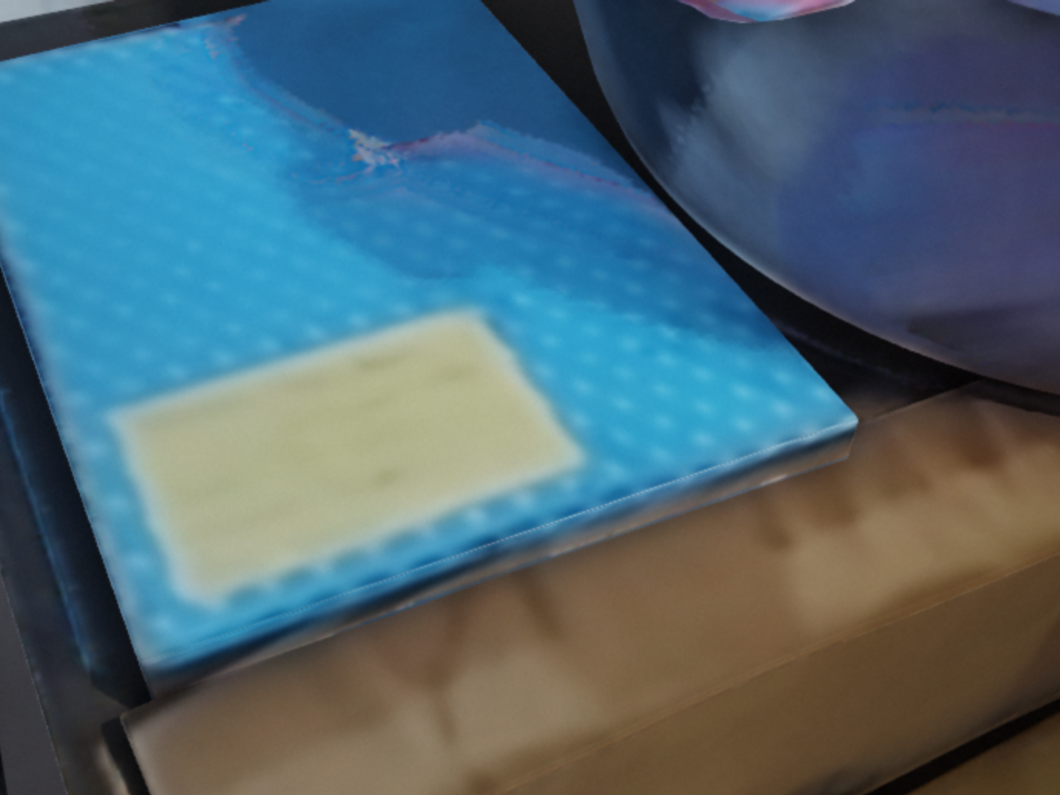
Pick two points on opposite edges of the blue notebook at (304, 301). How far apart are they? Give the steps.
Real size ≈ 16.2 cm
Endpoints: (44, 392), (645, 182)
Size in pixels = sqrt((645 - 44)^2 + (392 - 182)^2) = 637 px
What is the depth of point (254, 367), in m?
0.309
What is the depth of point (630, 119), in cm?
36.3
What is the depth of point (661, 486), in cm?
29.1
